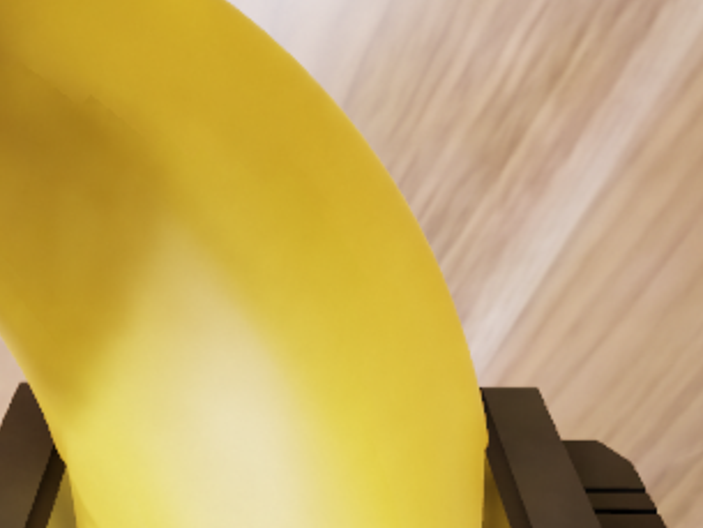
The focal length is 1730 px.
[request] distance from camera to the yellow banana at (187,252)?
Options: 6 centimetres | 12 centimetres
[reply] 12 centimetres
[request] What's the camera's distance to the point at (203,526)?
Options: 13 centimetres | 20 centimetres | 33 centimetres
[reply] 13 centimetres
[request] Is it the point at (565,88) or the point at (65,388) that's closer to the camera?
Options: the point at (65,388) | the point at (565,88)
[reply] the point at (65,388)
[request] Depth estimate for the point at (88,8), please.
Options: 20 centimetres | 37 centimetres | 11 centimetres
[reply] 11 centimetres
